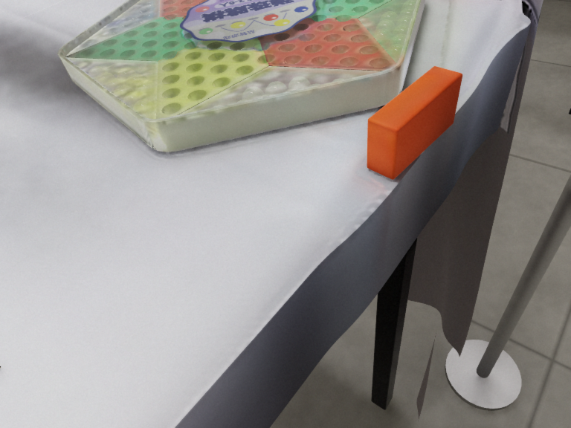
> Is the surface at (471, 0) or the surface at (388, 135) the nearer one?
The surface at (388, 135)
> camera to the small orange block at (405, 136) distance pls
Roughly 18.8 cm
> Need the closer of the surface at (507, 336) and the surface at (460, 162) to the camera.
The surface at (460, 162)
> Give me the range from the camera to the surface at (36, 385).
Roughly 15.2 cm
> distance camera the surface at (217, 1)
Roughly 33.3 cm
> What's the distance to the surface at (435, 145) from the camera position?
Roughly 22.5 cm
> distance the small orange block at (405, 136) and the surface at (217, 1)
Roughly 22.5 cm
